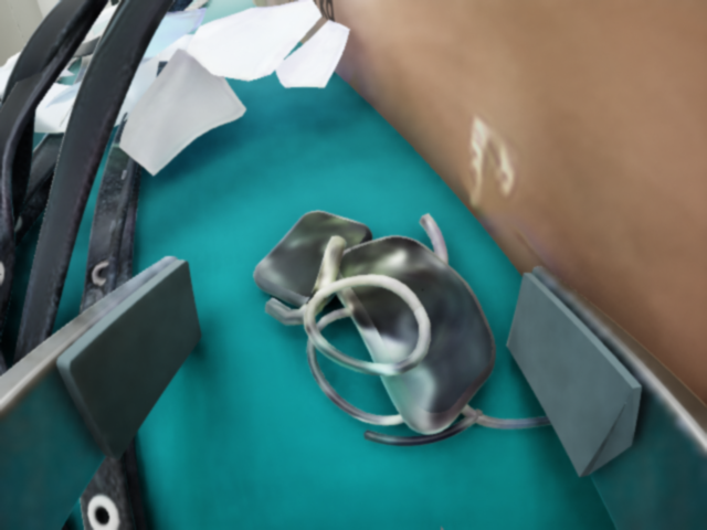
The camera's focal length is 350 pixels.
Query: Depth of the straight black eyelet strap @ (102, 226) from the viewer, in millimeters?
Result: It's roughly 101mm from the lens.
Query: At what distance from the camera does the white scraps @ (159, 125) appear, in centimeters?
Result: Somewhere near 11.0cm.
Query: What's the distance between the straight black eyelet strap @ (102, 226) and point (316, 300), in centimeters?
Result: About 9.0cm apart.
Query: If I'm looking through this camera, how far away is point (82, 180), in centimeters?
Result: Close to 7.5cm.
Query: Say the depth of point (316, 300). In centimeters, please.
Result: 7.0cm, roughly.
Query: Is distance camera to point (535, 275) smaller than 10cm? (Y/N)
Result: Y
